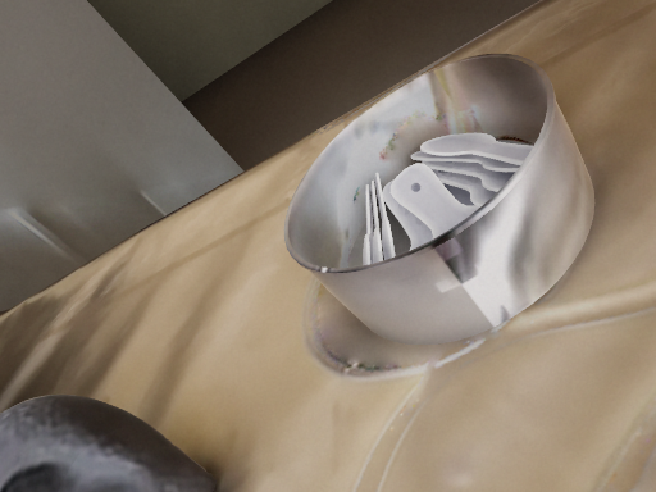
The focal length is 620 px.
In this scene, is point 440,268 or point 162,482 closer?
point 440,268

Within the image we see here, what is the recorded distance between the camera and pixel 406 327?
0.637 ft

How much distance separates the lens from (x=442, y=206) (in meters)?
0.215

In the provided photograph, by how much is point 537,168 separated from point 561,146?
1.5 centimetres

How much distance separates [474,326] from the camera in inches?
7.39

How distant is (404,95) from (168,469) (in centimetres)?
15.7

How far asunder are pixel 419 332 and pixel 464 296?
22 millimetres

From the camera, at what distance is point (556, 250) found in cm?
18.1

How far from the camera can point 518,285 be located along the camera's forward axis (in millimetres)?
180

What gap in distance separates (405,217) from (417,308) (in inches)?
2.01

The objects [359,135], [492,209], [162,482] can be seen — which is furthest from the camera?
[359,135]

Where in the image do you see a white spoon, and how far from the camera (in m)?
[390,251], 0.197 m

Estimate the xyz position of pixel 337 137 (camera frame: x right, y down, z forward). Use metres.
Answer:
(0.004, -0.042, 0.241)

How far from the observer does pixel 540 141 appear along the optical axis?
168 millimetres

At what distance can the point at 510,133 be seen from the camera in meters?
0.237

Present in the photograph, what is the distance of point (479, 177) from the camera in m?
0.212

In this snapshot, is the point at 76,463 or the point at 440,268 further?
the point at 76,463

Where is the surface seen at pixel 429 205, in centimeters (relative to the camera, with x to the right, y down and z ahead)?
(3.6, -1.4, 21.9)
